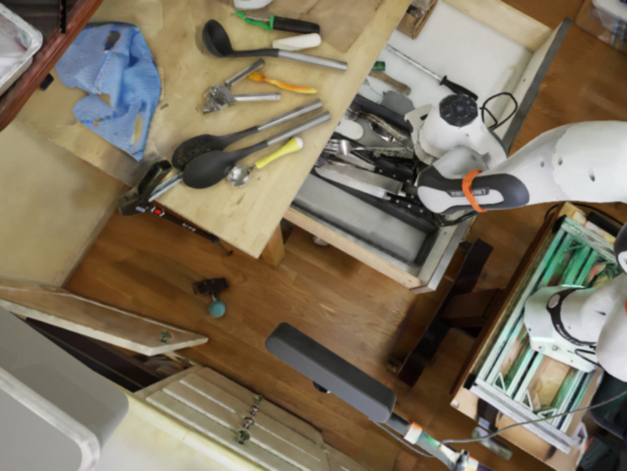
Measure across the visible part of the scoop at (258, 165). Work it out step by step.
Physical span ≈ 18.1 cm
Edges: (227, 181), (302, 144)
Span in pixels = √((302 - 227)² + (181 - 144)²) = 84 px
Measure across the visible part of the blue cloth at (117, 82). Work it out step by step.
Physical span ≈ 22.7 cm
Edges: (88, 127), (145, 43)
Span in pixels = √((145 - 88)² + (127 - 43)²) = 102 px
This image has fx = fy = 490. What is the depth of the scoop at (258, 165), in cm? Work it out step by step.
Depth = focal length × physical span / span in pixels = 490 × 18.1 / 84 = 105.6 cm
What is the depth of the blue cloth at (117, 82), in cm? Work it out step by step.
Depth = focal length × physical span / span in pixels = 490 × 22.7 / 102 = 109.0 cm
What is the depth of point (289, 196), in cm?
105.8
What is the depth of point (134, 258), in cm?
188.8
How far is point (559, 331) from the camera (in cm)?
105.1
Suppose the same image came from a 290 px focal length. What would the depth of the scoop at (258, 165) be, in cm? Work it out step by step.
Depth = focal length × physical span / span in pixels = 290 × 18.1 / 84 = 62.5 cm
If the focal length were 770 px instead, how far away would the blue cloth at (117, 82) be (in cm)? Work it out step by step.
Depth = focal length × physical span / span in pixels = 770 × 22.7 / 102 = 171.4 cm
